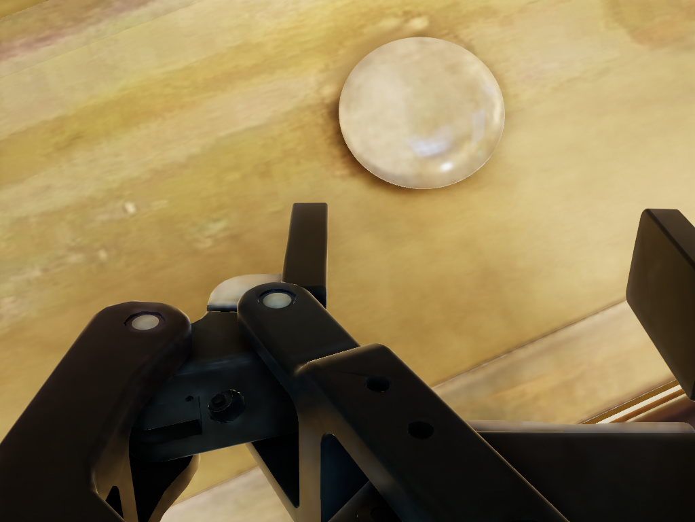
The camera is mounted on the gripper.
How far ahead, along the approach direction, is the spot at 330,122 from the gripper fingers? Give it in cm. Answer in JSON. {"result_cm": 8}
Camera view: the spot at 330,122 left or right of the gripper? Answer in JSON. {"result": "left"}
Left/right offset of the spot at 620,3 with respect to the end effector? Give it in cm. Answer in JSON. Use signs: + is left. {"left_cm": -6}
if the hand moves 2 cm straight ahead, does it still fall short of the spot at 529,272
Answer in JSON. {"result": true}
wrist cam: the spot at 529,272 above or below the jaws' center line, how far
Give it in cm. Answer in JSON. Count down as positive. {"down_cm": 3}
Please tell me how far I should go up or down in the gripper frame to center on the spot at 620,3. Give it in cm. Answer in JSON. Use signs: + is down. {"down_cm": -3}
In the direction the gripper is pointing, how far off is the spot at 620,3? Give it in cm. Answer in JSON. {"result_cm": 10}
